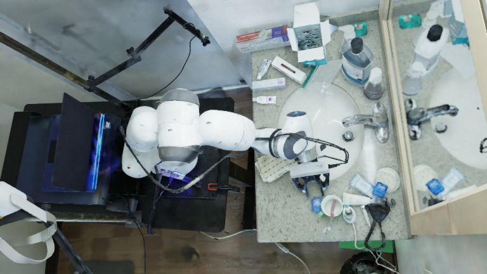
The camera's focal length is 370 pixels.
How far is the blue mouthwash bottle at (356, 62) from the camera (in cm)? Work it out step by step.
Real span ≈ 10.7 cm
Endpoints: (342, 58), (370, 67)
Span in the image = √((370 - 342)² + (67 - 58)²) = 29 px
Depth = focal length · real span / span in the image = 370 · 10.7 / 29 = 136.5 cm
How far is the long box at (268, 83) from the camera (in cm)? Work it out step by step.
Real span ≈ 14.5 cm
Endpoints: (252, 86), (285, 82)
Span in the image = √((285 - 252)² + (86 - 82)²) = 33 px
Depth = focal length · real span / span in the image = 370 · 14.5 / 33 = 162.6 cm
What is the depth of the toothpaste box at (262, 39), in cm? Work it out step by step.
Real span ≈ 8.8 cm
Endpoints: (260, 30), (264, 49)
Span in the image = √((264 - 260)² + (49 - 30)²) = 19 px
Depth = focal length · real span / span in the image = 370 · 8.8 / 19 = 171.4 cm
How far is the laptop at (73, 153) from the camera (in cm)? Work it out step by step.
Real span ≈ 38.0 cm
Endpoints: (68, 191), (81, 102)
Span in the image = √((81 - 68)² + (191 - 102)²) = 90 px
Depth = focal length · real span / span in the image = 370 · 38.0 / 90 = 156.2 cm
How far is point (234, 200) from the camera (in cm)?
240.0
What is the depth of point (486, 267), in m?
0.592
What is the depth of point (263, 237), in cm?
144.4
